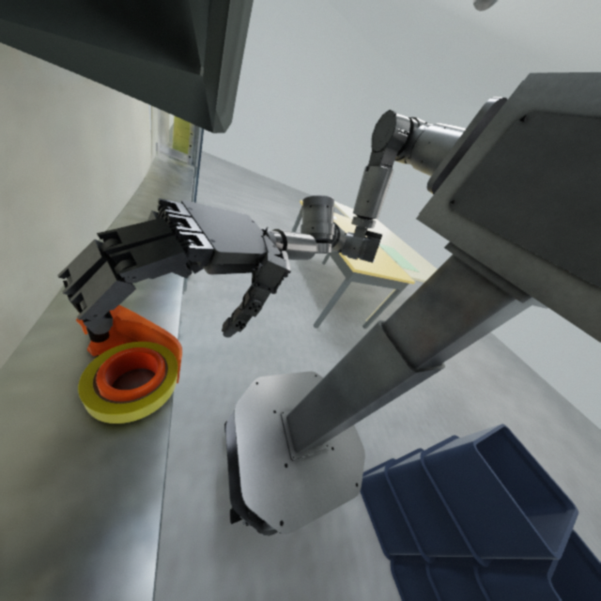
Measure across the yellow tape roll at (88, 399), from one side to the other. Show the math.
Actual size ≈ 10.9 cm
Opposite edges: (112, 347), (146, 415)
Apparent size = √((146 - 112)² + (415 - 347)²) = 76 px
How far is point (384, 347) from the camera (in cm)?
47.8
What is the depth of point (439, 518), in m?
0.83
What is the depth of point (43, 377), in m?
0.27
